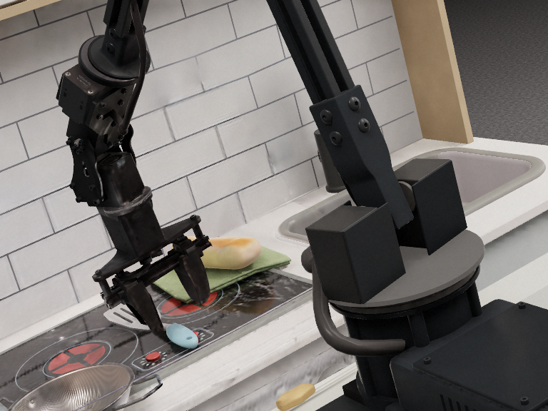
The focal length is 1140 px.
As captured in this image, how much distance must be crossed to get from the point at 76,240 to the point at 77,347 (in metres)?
0.14

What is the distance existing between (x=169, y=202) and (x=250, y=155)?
4.10 inches

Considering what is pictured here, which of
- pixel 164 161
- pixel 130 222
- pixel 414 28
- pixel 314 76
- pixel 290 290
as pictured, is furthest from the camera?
pixel 414 28

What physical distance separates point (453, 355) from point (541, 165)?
0.51 m

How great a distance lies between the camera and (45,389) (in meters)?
0.87

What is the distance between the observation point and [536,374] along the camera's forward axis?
1.979ft

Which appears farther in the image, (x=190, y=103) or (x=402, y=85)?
(x=402, y=85)

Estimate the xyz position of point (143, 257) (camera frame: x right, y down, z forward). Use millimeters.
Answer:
(-104, 42, 905)

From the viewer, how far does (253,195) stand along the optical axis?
119.4 cm

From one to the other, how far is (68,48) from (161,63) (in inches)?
3.84

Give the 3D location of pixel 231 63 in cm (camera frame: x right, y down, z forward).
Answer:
(-4.3, -14.5, 115.9)

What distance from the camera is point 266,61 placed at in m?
1.18

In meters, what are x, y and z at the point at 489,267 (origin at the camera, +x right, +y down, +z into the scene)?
(0.193, 0.056, 1.019)

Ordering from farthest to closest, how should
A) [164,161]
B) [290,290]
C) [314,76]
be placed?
1. [164,161]
2. [290,290]
3. [314,76]

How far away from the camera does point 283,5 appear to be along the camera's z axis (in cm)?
67.4

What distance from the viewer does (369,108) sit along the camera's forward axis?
2.237 feet

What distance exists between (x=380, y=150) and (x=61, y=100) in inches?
10.33

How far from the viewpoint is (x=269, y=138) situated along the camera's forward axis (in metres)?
1.20

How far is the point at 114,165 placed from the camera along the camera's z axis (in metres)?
0.88

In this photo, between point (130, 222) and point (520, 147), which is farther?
point (520, 147)

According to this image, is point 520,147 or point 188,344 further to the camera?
point 520,147

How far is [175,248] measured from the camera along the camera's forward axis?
934 mm

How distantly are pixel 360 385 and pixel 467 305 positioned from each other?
0.09 m
